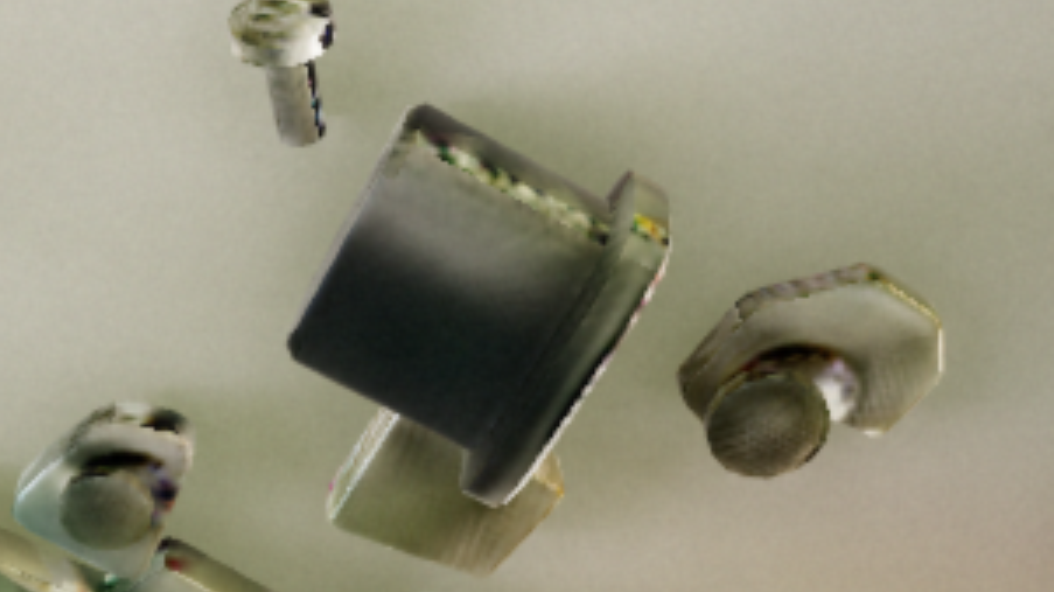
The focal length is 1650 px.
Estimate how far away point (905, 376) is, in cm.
10.9
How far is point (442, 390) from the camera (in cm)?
9.8
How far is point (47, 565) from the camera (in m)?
0.116
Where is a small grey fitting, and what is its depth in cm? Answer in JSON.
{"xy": [793, 362], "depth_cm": 10.8}
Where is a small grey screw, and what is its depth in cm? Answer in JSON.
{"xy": [271, 26], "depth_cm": 9.2}
